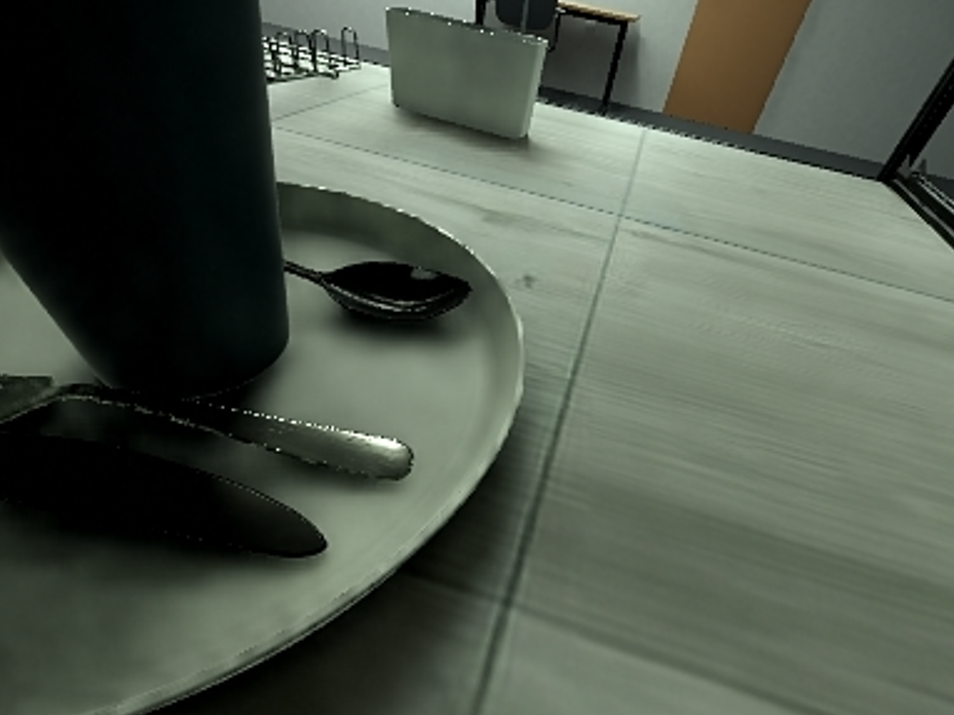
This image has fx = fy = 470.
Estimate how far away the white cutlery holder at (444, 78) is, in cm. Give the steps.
Physical size ≈ 15.2 cm
Edge pixels: (389, 56), (537, 91)
Size in the image = √((537 - 389)² + (91 - 56)²) = 152 px
Depth = focal length × physical size / size in the image = 470 × 15.2 / 152 = 47.0 cm
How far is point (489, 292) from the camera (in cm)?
21.6
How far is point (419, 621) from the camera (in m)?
0.124
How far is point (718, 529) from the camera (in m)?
0.160
